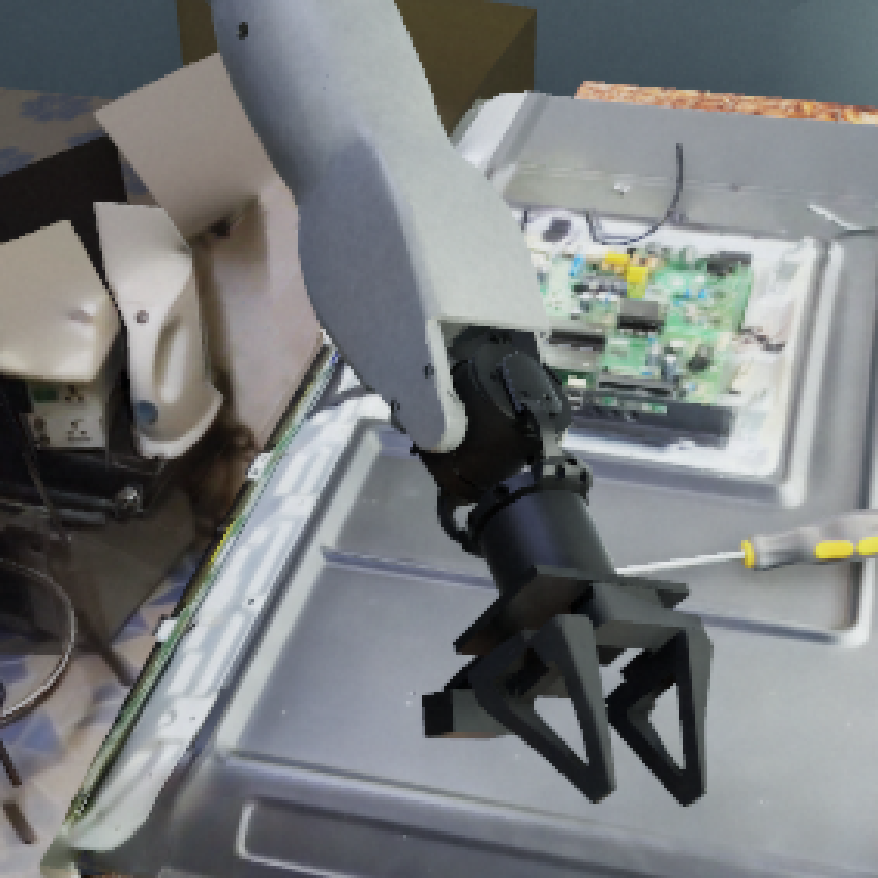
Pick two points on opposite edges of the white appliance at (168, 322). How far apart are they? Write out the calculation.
Actual size ~ 11.5 cm
Edges: (127, 331), (198, 317)
Size in the image = sqrt((198 - 127)**2 + (331 - 317)**2) = 72 px
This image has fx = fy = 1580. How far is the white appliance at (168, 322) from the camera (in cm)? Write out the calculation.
Distance = focal length * actual size / size in the image = 1580 * 11.5 / 72 = 252.4 cm
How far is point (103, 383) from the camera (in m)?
2.325
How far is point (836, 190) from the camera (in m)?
1.435
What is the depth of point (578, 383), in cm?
113.6
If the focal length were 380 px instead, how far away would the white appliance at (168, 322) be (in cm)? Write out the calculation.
Distance = focal length * actual size / size in the image = 380 * 11.5 / 72 = 60.7 cm
